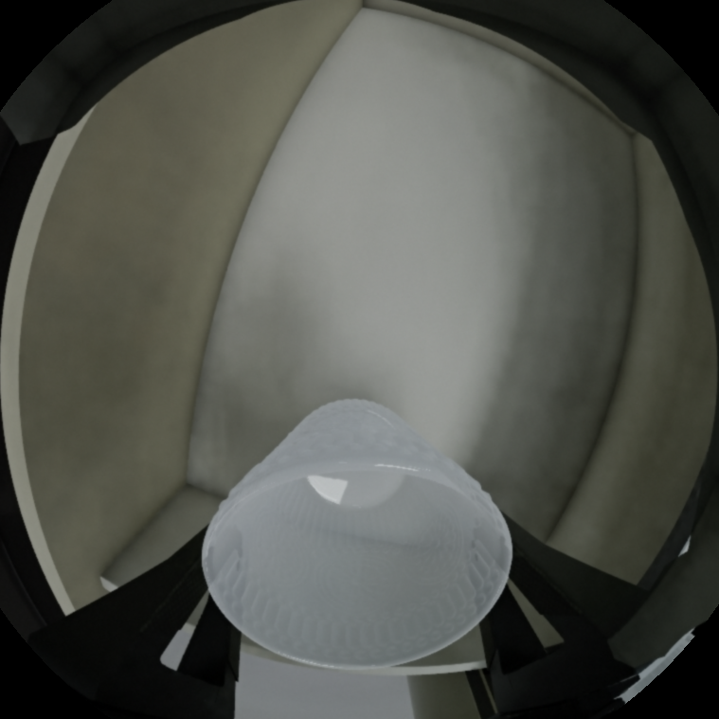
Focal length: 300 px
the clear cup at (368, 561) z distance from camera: 107 mm
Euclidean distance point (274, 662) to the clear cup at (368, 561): 863 mm
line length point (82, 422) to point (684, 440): 344 mm
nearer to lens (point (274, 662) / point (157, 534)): point (157, 534)
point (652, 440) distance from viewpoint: 149 mm
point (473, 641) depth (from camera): 114 mm
